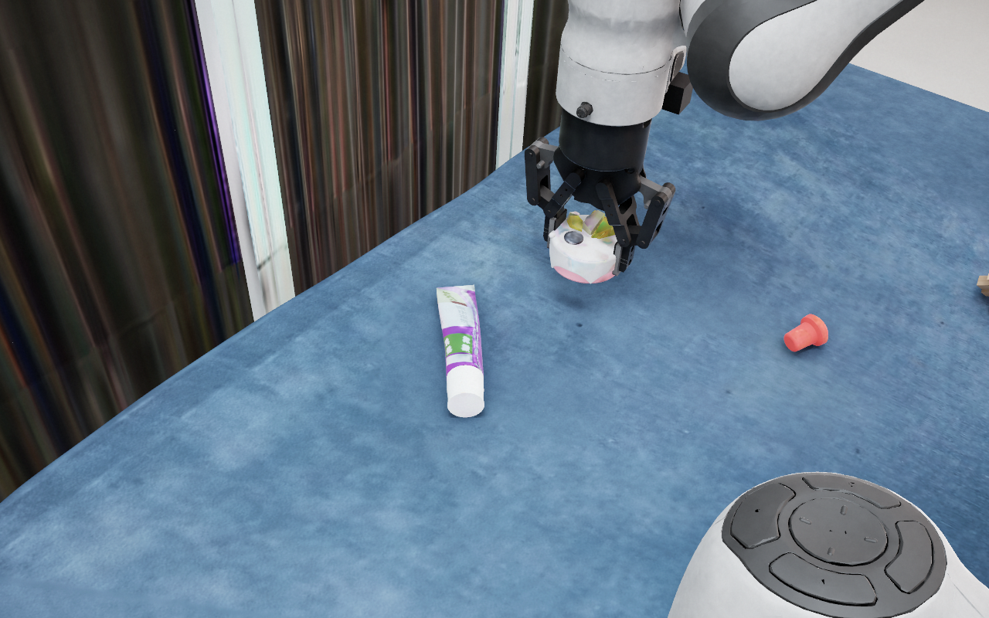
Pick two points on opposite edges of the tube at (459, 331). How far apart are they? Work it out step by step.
Actual size ≈ 3.5 cm
Endpoints: (442, 333), (479, 329)
Size in the image = √((479 − 442)² + (333 − 329)²) = 37 px
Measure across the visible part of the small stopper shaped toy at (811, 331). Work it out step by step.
Actual size ≈ 4.0 cm
Endpoints: (792, 351), (823, 321)
Size in the image = √((823 − 792)² + (351 − 321)²) = 43 px
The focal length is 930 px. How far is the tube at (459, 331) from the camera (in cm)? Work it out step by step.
Distance = focal length × actual size ÷ size in the image = 930 × 3.5 ÷ 37 = 88.0 cm
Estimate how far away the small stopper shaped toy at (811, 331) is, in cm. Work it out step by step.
Distance = focal length × actual size ÷ size in the image = 930 × 4.0 ÷ 43 = 86.5 cm
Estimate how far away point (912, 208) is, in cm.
106.3
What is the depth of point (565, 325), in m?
0.891
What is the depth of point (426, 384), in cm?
82.7
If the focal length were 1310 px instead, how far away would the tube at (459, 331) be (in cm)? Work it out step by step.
Distance = focal length × actual size ÷ size in the image = 1310 × 3.5 ÷ 37 = 123.9 cm
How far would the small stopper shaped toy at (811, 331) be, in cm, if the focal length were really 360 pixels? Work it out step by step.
Distance = focal length × actual size ÷ size in the image = 360 × 4.0 ÷ 43 = 33.5 cm
